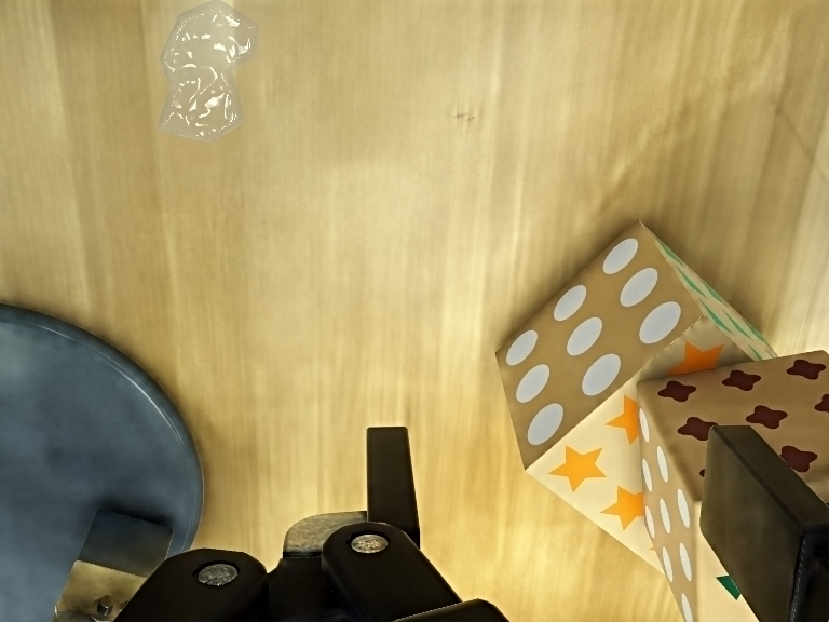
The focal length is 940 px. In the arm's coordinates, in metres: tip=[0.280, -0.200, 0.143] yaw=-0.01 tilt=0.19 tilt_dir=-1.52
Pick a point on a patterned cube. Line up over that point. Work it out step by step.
Patterned cube: at (664, 327)
Where the gripper would land: (467, 177)
Gap right in the picture ≈ 0.050 m
Gap up in the picture ≈ -0.023 m
Picture right, in the arm's axes = (cos(yaw), sin(yaw)) = (cos(-0.01), sin(-0.01)) = (1.000, -0.010)
Picture up, in the arm's axes = (-sin(yaw), cos(yaw)) = (0.010, 1.000)
Move = gap right · picture right + gap up · picture up = 0.050 · (1.000, -0.010) + (-0.023) · (0.010, 1.000) = (0.050, -0.024) m
Target = tip + move = (0.280, -0.200) + (0.050, -0.024) = (0.330, -0.224) m
Distance to move = √(0.050² + (-0.024)²) = 0.055 m
Lined up already (within 0.02 m)? 0.055 ≥ 0.02, so no
